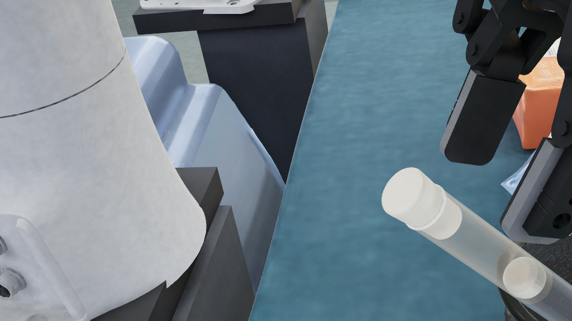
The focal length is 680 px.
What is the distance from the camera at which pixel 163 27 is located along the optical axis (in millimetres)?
841

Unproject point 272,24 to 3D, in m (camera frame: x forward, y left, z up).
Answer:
(0.812, 0.016, 0.164)

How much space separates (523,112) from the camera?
51.2 centimetres

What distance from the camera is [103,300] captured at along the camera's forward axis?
1.349ft

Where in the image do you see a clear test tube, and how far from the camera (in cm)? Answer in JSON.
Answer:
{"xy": [487, 250], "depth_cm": 26.0}

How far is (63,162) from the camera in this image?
374 mm

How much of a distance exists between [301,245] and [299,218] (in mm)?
31

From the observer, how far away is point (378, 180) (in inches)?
20.53

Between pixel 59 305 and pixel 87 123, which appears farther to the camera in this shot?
pixel 59 305

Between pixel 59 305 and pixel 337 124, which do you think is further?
pixel 337 124

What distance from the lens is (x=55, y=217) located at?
379 mm

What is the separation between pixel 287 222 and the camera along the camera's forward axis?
1.633 feet

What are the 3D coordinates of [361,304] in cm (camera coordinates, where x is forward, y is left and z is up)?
(42.0, -4.7, -9.0)

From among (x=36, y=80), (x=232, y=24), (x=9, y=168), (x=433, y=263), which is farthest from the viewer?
(x=232, y=24)

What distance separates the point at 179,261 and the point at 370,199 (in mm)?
152

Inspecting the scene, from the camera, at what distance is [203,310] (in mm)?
465

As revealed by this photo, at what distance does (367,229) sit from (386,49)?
284mm

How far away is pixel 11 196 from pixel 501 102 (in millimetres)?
266
